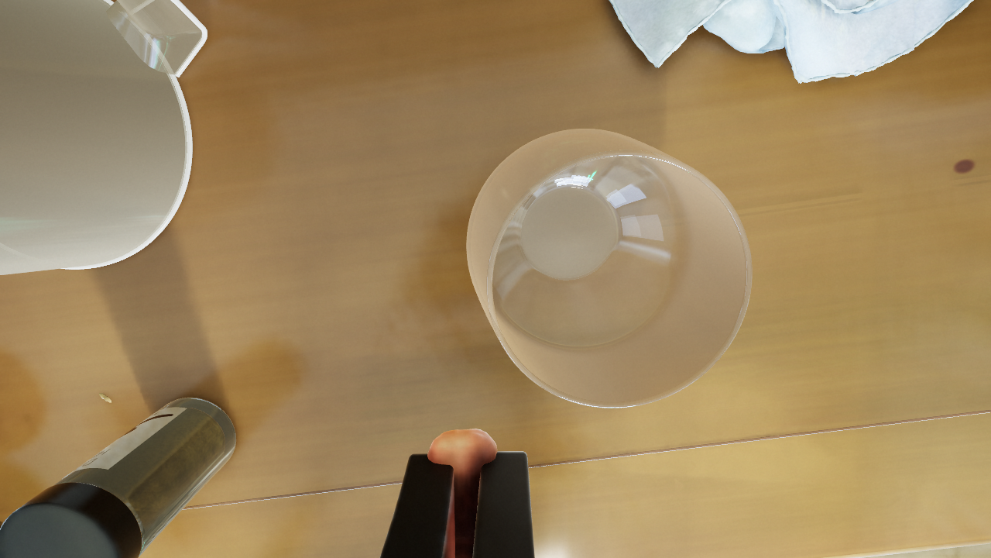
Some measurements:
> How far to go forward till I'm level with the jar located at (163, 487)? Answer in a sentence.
I'd say 4.3 in.
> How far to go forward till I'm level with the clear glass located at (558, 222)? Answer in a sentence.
I'd say 6.3 in.
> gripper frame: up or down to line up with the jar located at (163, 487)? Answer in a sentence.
It's down.
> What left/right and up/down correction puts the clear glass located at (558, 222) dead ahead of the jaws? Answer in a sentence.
Translate 1.3 in right and 1.0 in up.
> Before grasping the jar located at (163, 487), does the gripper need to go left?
Yes.
